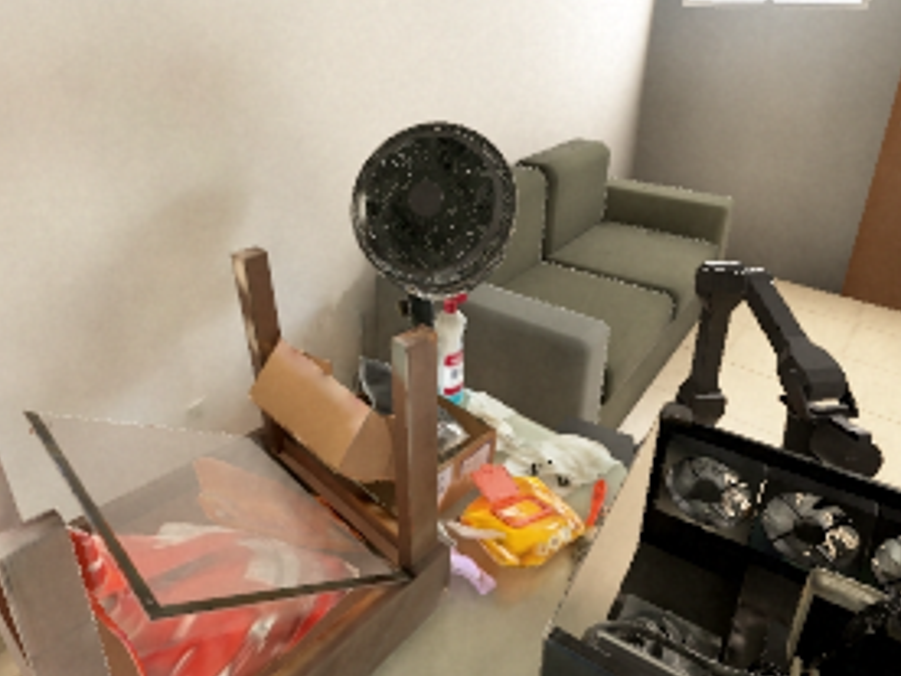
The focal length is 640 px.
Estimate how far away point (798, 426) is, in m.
0.902
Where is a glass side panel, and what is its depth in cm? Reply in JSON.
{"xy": [194, 547], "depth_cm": 67.9}
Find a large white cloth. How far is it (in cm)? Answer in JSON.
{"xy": [569, 462], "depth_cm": 120.4}
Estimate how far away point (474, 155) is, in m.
1.745
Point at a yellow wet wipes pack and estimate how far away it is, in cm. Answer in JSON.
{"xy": [504, 494], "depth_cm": 107.2}
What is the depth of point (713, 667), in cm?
62.1
